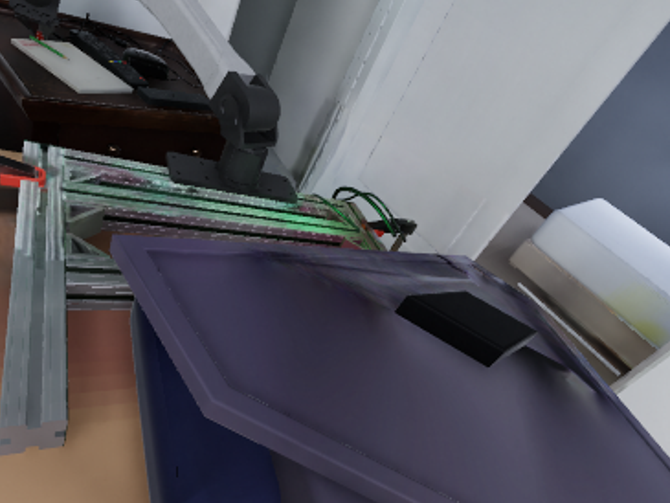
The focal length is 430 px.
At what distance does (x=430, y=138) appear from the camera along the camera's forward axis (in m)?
1.965

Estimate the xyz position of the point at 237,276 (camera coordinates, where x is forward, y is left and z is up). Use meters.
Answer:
(0.361, 0.080, -0.023)

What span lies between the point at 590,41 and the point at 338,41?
45.69 inches

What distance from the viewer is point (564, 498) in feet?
1.071

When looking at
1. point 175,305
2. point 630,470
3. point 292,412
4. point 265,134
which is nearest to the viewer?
point 292,412

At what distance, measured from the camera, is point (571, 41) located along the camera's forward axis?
1554 millimetres

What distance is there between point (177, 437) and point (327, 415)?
11.0cm

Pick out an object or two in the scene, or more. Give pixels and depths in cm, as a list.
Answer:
- purple-grey flat panel [333, 391]: 31.0 cm
- white notepad [100, 78]: 95.4 cm

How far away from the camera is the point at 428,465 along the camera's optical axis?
296 millimetres

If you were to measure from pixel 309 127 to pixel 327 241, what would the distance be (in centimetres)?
182.2

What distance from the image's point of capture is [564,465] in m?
0.356

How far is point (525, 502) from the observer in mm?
307

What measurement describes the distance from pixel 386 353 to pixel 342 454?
11.4 cm

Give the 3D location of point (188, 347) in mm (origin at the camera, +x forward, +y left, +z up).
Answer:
(283, 95, -64)

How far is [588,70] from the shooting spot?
5.001 feet

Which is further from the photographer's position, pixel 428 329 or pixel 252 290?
pixel 428 329

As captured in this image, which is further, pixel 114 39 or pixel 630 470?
pixel 114 39

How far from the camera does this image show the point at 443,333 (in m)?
0.409
